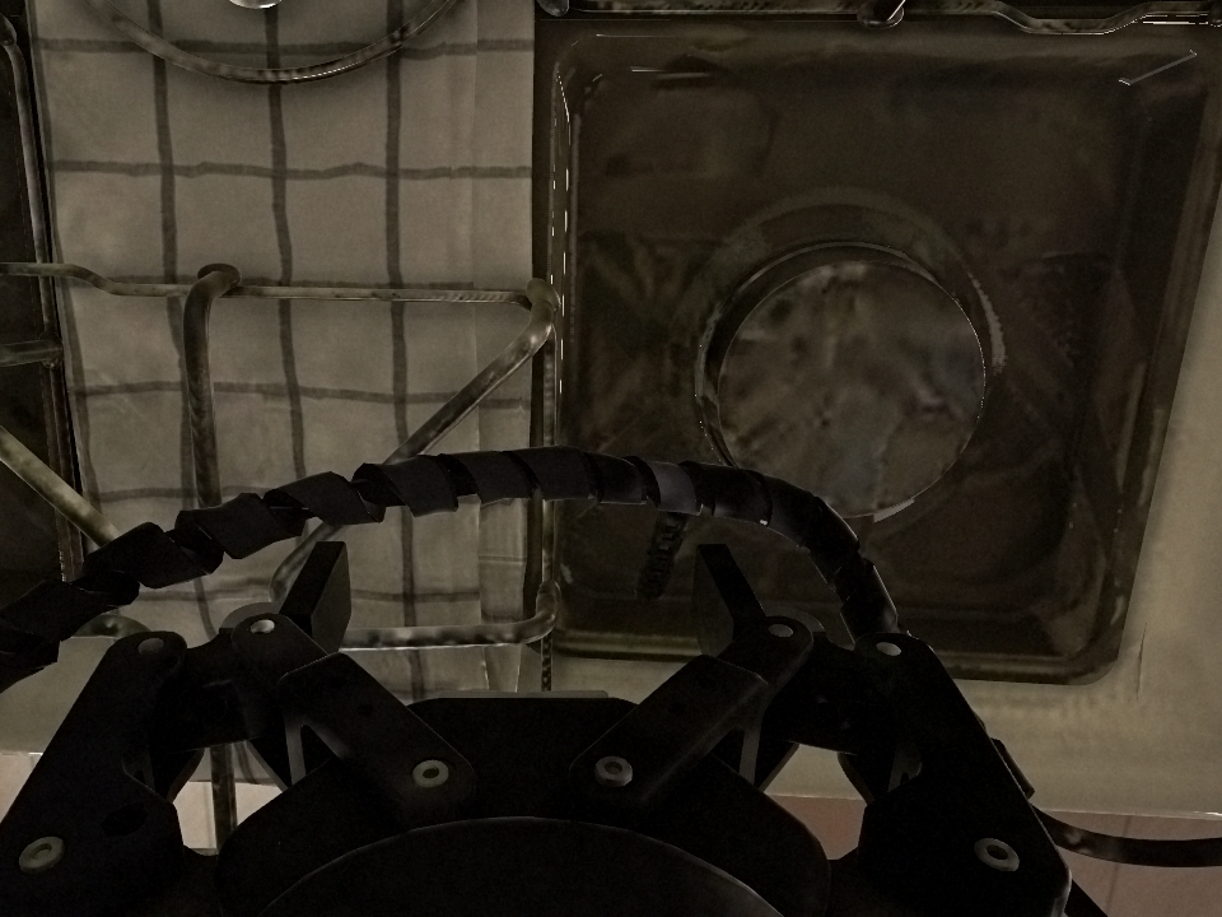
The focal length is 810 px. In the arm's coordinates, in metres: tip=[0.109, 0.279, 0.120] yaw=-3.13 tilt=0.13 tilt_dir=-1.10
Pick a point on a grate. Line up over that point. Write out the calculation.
Grate: pixel (60, 497)
Spot straight below the gripper: (535, 473)
Gap right in the image ≈ -0.138 m
Gap up in the image ≈ 0.008 m (measured in the arm's xy plane; from this camera angle, the point appears below the landing spot)
Image right, in the arm's axes = (cos(yaw), sin(yaw)) = (cos(-3.13), sin(-3.13)) = (-1.000, -0.012)
Image up, in the arm's axes = (-sin(yaw), cos(yaw)) = (0.012, -1.000)
Move = gap right * image right + gap up * image up = -0.138 * (-1.000, -0.012) + 0.008 * (0.012, -1.000) = (0.138, -0.006) m
Target = tip + move = (0.109, 0.279) + (0.138, -0.006) = (0.247, 0.273) m
Distance to move = sqrt(0.138^2 + (-0.006)^2) = 0.138 m
Lined up before the move (within 0.02 m)? 0.138 >= 0.02, so no
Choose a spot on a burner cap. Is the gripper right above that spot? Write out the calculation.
Burner cap: pixel (884, 343)
Spot straight below the gripper: (535, 473)
Gap right in the image ≈ 0.114 m
Gap up in the image ≈ 0.049 m
Image right, in the arm's axes = (cos(yaw), sin(yaw)) = (cos(-3.13), sin(-3.13)) = (-1.000, -0.012)
Image up, in the arm's axes = (-sin(yaw), cos(yaw)) = (0.012, -1.000)
Move = gap right * image right + gap up * image up = 0.114 * (-1.000, -0.012) + 0.049 * (0.012, -1.000) = (-0.113, -0.050) m
Target = tip + move = (0.109, 0.279) + (-0.113, -0.050) = (-0.004, 0.229) m
Distance to move = sqrt((-0.113)^2 + (-0.050)^2) = 0.124 m
Lined up (within 0.02 m)? 0.124 >= 0.02, so no
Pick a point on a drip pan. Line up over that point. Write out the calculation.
Drip pan: pixel (628, 17)
Spot straight below the gripper: (535, 473)
Gap right in the image ≈ 0.029 m
Gap up in the image ≈ 0.150 m
Image right, in the arm's axes = (cos(yaw), sin(yaw)) = (cos(-3.13), sin(-3.13)) = (-1.000, -0.012)
Image up, in the arm's axes = (-sin(yaw), cos(yaw)) = (0.012, -1.000)
Move = gap right * image right + gap up * image up = 0.029 * (-1.000, -0.012) + 0.150 * (0.012, -1.000) = (-0.027, -0.150) m
Target = tip + move = (0.109, 0.279) + (-0.027, -0.150) = (0.082, 0.129) m
Distance to move = sqrt((-0.027)^2 + (-0.150)^2) = 0.152 m
Lined up before the move (within 0.02 m)? 0.152 >= 0.02, so no
